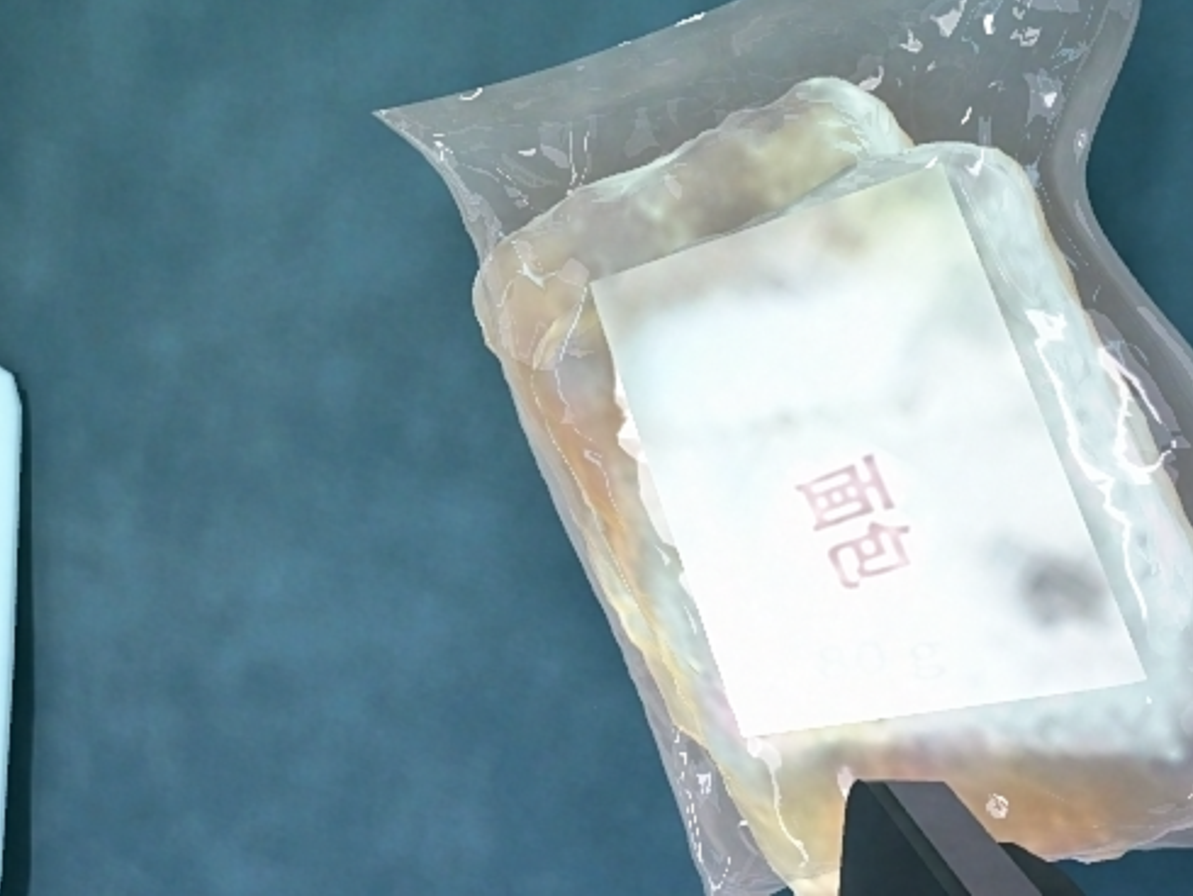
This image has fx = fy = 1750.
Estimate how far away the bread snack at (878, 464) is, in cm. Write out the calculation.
Physical span ≈ 8.4 cm
Endpoints: (587, 573), (1190, 348)
Apparent span = √((1190 − 587)² + (573 − 348)²) = 644 px
Distance = focal length × physical span / apparent span = 1750 × 8.4 / 644 = 22.8 cm
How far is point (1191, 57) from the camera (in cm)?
24.1
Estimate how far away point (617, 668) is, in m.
0.297
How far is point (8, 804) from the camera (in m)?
0.359
